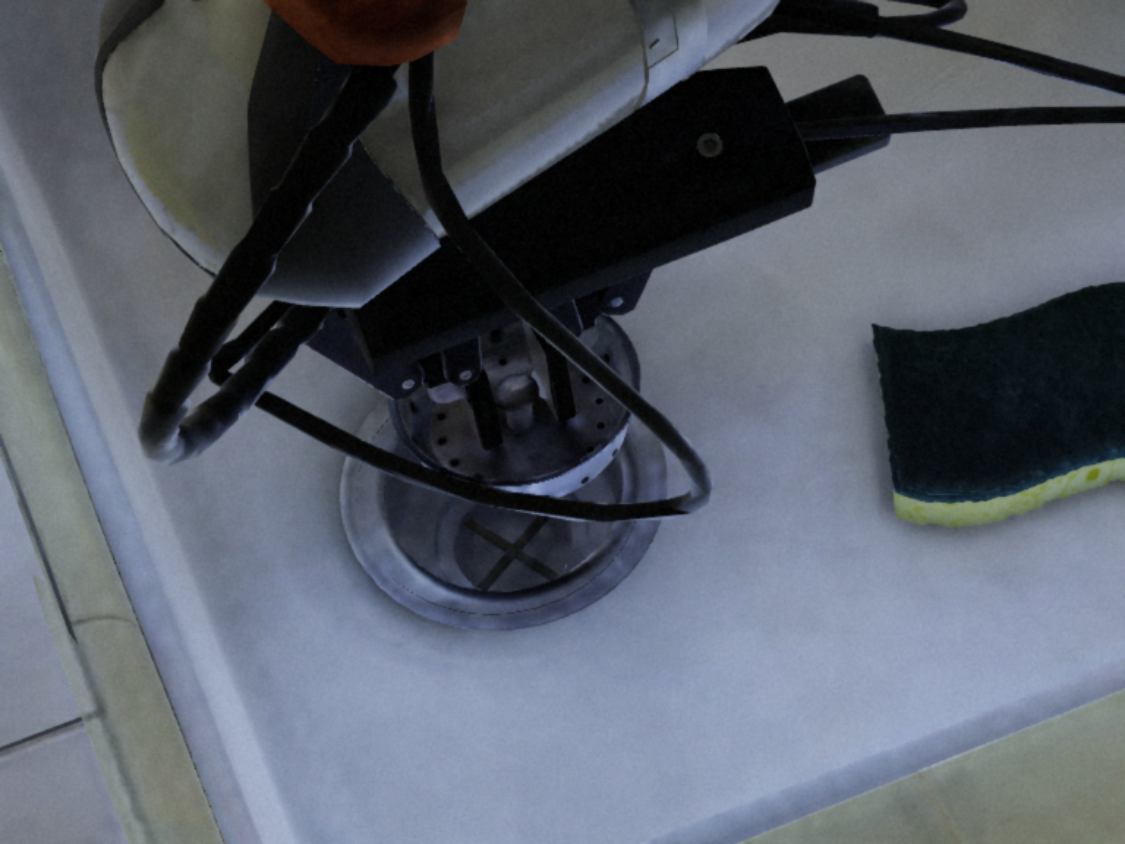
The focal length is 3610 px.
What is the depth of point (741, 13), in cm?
89.4
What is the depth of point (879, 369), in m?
1.25
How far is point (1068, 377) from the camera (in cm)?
123.5
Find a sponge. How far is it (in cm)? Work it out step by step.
Pixel: (1020, 402)
Endpoints: (997, 317), (1027, 511)
Apparent size = sqrt((1027 - 997)**2 + (511 - 317)**2) = 196 px
True size ~ 7.0 cm
Distance from the camera = focal length * true size / apparent size = 3610 * 7.0 / 196 = 128.9 cm
